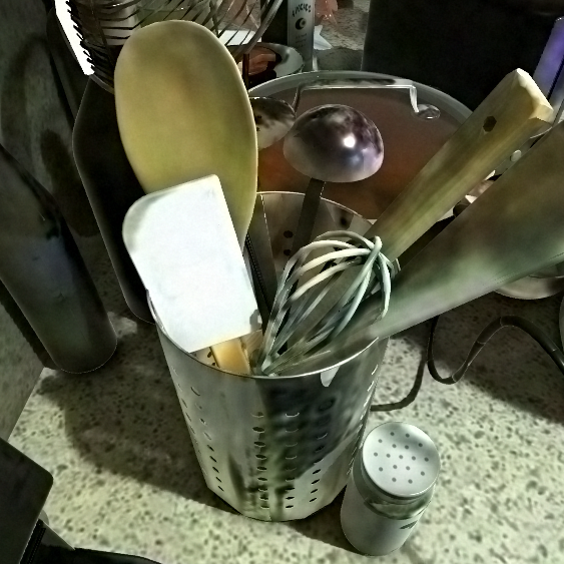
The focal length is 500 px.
Q1. distance camera the steel ladle seen at <338, 130>
A1. 263 millimeters.

Q2. What's the depth of the surface at <562, 225> in this frame?
A2. 162 millimeters.

Q3. Calculate the distance from the steel ladle seen at <338, 130> to the surface at <496, 20>.
A3. 316 millimeters.

